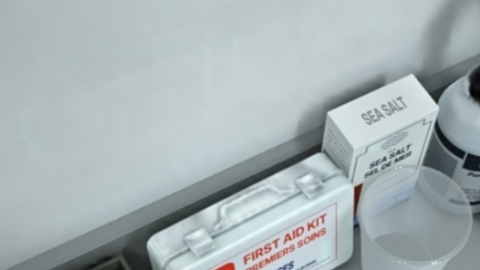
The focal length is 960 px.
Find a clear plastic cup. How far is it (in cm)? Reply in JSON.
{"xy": [399, 224], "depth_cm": 104.0}
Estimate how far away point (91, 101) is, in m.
0.746
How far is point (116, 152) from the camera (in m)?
0.820
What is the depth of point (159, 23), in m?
0.718
